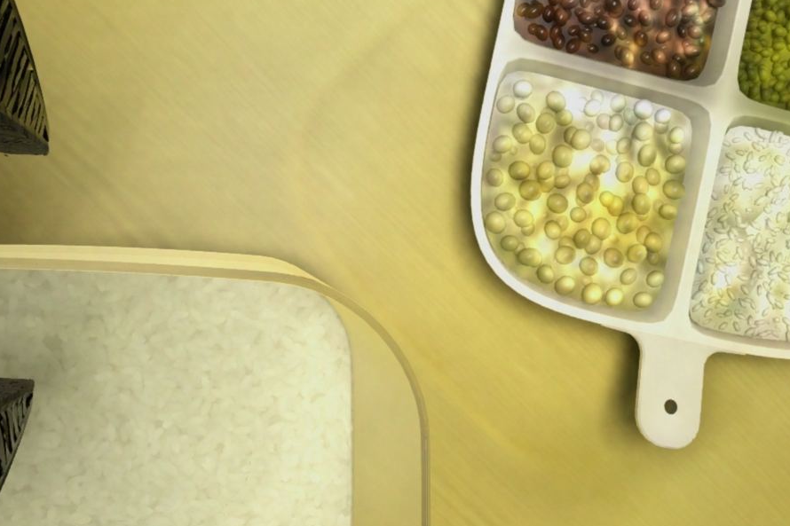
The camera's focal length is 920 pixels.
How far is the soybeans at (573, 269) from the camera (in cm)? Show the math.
Actual size: about 2.3 cm
Endpoints: (560, 295), (593, 234)
Size in the image = sqrt((593 - 560)^2 + (295 - 234)^2) = 69 px
Depth = focal length * actual size / size in the image = 920 * 2.3 / 69 = 30.7 cm
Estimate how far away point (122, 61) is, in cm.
29.3
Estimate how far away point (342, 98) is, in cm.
30.6
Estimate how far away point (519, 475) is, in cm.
32.0
